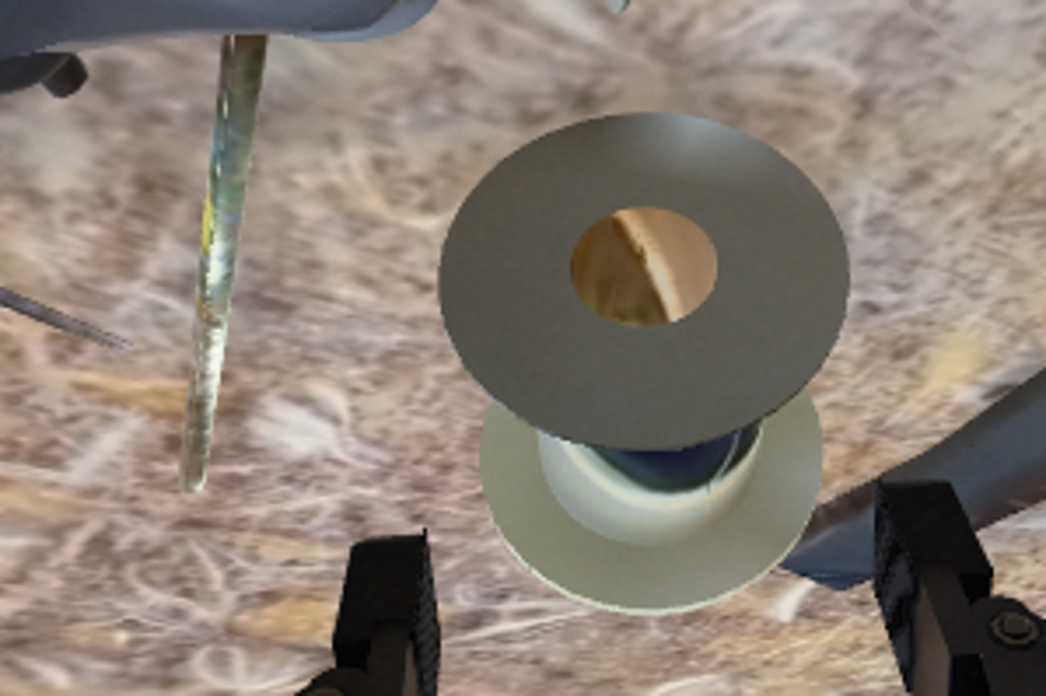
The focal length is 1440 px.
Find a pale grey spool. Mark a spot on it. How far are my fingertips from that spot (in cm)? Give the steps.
Where the fingertips would meet: at (655, 553), depth ~ 17.3 cm
Pale grey spool: at (704, 257), depth ~ 19.0 cm
Forward = object depth - fingertip depth = 19.0 - 17.3 = 1.7 cm
Right of the fingertips ~ 0.6 cm
Down from the fingertips ~ -3.5 cm
Straight-line distance = sqrt(forward**2 + right**2 + down**2) = sqrt(1.7**2 + 0.6**2 + (-3.5)**2) = 3.9 cm
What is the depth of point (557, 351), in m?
0.175
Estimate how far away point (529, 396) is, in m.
0.171
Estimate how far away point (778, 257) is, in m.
0.184
